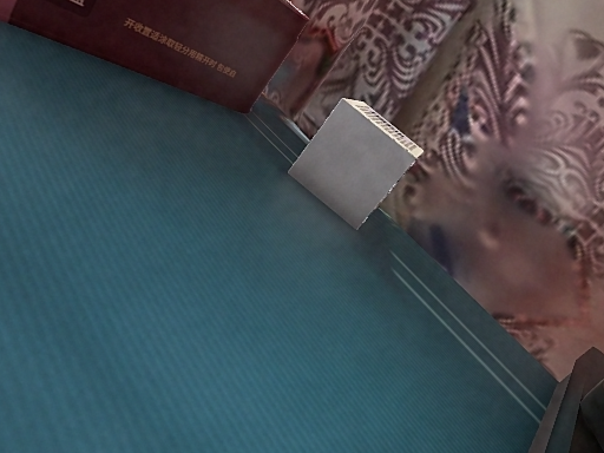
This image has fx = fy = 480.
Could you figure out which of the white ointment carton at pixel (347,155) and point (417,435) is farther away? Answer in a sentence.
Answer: My answer is the white ointment carton at pixel (347,155).
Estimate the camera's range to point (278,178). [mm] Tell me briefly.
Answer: Somewhere near 220 millimetres.
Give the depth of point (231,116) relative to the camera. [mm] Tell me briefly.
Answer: 250 millimetres or so.
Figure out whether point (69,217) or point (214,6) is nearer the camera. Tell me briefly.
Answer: Point (69,217).
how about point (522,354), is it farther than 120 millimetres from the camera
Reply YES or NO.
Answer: YES
